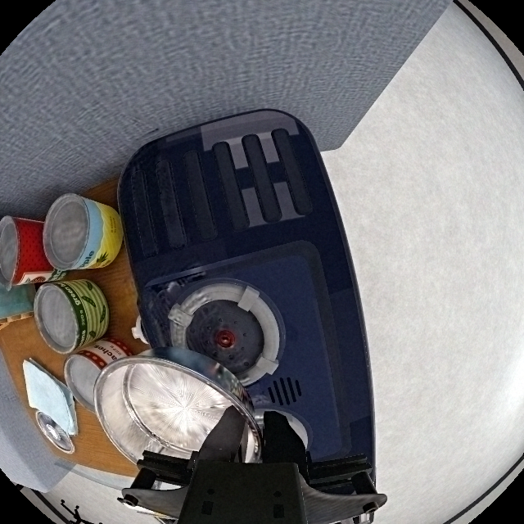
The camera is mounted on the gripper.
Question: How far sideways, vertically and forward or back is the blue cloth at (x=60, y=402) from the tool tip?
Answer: Should be 28.3 cm left, 11.0 cm down and 8.1 cm forward.

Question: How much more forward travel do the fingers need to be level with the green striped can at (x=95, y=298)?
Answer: Around 7.5 cm forward.

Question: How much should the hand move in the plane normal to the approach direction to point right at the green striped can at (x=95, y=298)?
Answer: To line the gripper up with the green striped can at (x=95, y=298) in its own frame, it should move 16.0 cm left and 5.4 cm up.

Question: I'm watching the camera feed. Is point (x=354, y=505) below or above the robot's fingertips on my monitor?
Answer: Point (x=354, y=505) appears below the robot's fingertips in the image.

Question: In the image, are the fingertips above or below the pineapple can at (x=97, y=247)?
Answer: In the image, the fingertips are below the pineapple can at (x=97, y=247).

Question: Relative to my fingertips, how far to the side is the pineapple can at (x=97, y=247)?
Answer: About 13.8 cm left.

